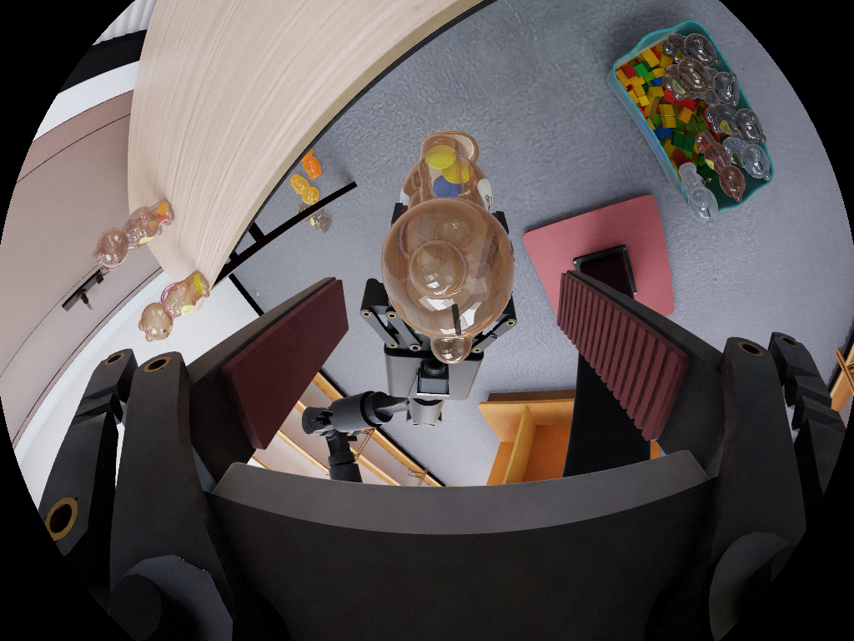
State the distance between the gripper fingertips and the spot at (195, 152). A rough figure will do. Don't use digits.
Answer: Forty-two centimetres.
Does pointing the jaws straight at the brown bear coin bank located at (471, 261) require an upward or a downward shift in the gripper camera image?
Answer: Up.
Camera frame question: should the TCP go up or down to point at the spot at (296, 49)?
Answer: Up.
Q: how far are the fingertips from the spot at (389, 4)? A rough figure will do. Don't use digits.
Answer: Twenty centimetres.
